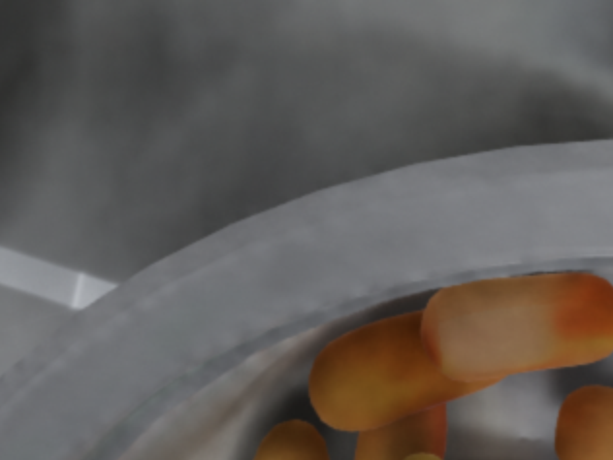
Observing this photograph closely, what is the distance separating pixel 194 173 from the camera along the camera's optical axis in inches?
4.62

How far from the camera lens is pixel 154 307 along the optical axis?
2.36 inches

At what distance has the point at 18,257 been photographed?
0.421 ft

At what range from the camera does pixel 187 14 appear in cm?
11.0

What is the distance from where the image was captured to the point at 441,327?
0.096m

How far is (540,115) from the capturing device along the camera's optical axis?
10.3cm

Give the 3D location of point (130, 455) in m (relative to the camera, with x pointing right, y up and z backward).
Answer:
(-0.017, -0.023, -0.078)

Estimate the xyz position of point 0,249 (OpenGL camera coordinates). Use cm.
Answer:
(-4.8, -0.3, -12.8)

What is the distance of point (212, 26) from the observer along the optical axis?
110mm

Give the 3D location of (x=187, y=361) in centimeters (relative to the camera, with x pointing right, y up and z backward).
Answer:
(-0.9, -1.1, -6.1)

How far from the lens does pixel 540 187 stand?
0.166 feet

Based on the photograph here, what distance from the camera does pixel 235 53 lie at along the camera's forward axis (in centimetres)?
11.0
